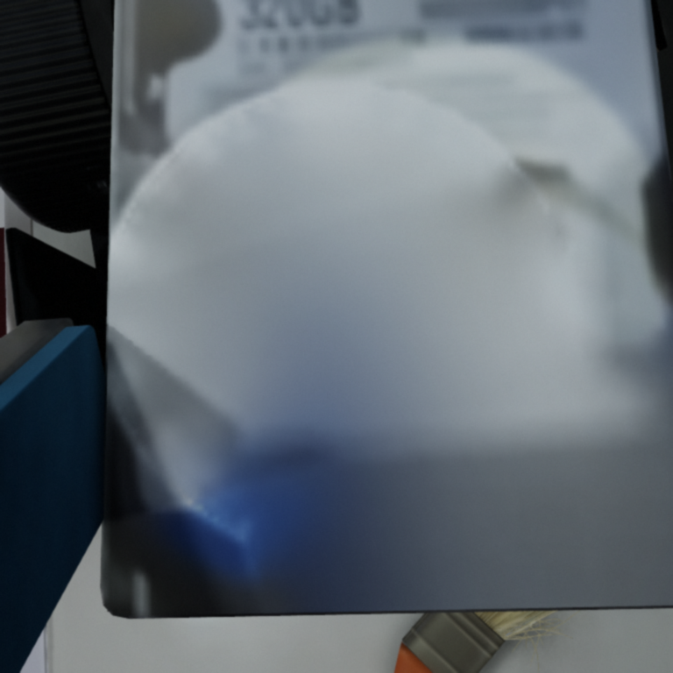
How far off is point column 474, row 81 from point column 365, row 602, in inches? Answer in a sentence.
The vector from point column 365, row 602 to point column 474, row 81 has a length of 2.5 inches.
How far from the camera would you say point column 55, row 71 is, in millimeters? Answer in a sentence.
The camera is separated from point column 55, row 71 by 176 millimeters.
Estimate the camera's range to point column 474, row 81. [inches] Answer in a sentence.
The camera sees point column 474, row 81 at a depth of 3.3 inches.
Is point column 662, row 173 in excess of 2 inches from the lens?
yes
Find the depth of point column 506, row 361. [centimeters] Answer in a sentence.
Along the camera's viewing axis, point column 506, row 361 is 7.9 centimeters out.
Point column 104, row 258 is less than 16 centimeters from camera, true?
no
